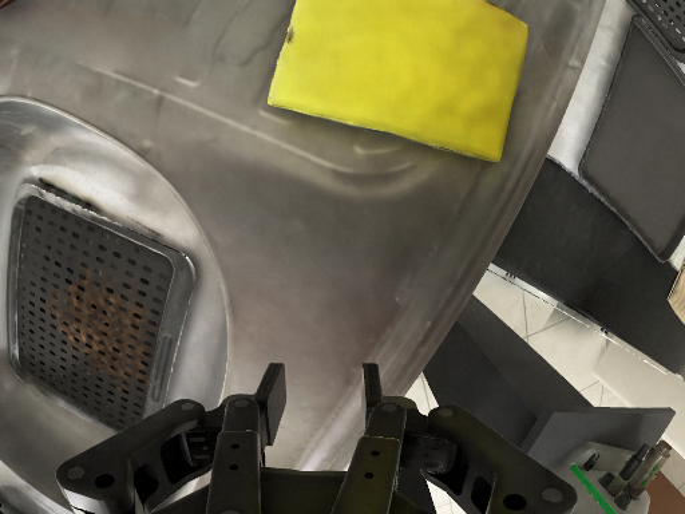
Q: Tell me the distance from the viewpoint to point (574,362).
Options: 0.78 m | 2.15 m | 1.29 m
A: 1.29 m
Q: closer to camera: the perforated tray seen at (165,359) or point (357,141)?
Options: point (357,141) | the perforated tray seen at (165,359)
A: point (357,141)
Q: If you measured from the camera, how much farther would point (682,117) be than point (501,127)?
Options: 0.07 m | 0.04 m | 0.14 m
A: 0.14 m
Q: Could you estimate how much farther point (626,360) is from the camera than point (145,394)?
Options: 0.56 m | 0.38 m | 0.81 m
A: 0.81 m
Q: Say the depth of point (348,501).
Options: 0.04 m | 0.06 m
A: 0.06 m
Q: Give an estimate of the distance between point (574,362) and point (501,127).
Options: 0.95 m | 0.57 m | 0.34 m | 1.57 m
A: 1.57 m
